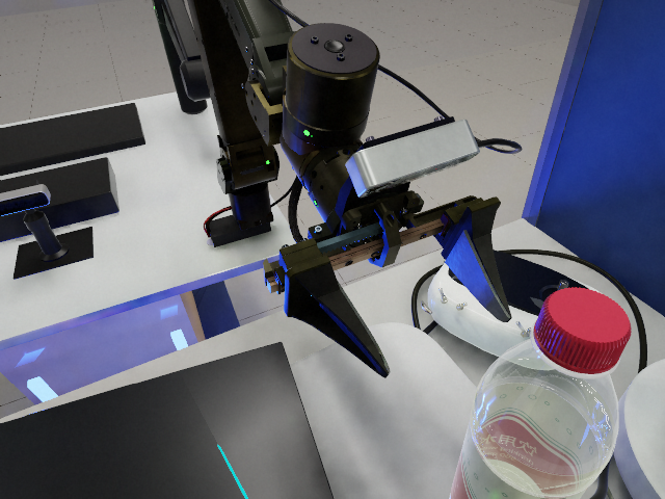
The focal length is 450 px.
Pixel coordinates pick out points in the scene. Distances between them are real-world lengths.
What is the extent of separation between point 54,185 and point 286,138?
62.1 centimetres

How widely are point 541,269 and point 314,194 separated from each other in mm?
335

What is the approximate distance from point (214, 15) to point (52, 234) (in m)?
0.41

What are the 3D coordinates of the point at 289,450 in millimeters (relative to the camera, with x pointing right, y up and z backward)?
(-33, -153, -343)

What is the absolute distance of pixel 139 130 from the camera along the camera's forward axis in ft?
3.24

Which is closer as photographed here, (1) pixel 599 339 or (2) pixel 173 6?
(1) pixel 599 339

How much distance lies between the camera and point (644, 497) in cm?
34.6

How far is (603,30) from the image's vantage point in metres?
0.49

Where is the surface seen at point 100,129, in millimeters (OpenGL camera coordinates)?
(-517, 267, -1003)

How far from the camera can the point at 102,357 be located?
2.680 ft

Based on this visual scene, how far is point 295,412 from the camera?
36.9 cm

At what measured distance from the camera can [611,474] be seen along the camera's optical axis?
400mm

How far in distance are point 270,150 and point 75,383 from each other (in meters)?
0.59

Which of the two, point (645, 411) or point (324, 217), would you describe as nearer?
point (324, 217)

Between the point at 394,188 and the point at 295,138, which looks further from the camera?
the point at 295,138

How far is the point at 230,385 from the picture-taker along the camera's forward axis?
393mm

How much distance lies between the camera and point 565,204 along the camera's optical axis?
24.14 inches
